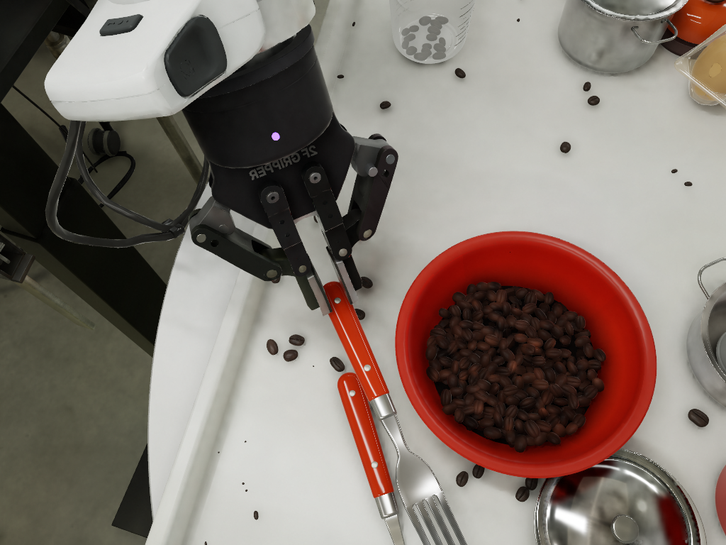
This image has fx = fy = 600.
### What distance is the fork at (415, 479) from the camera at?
364 millimetres

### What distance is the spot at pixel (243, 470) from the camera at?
415 millimetres

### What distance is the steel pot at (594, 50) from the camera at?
524 millimetres

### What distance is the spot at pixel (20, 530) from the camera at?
1087 millimetres

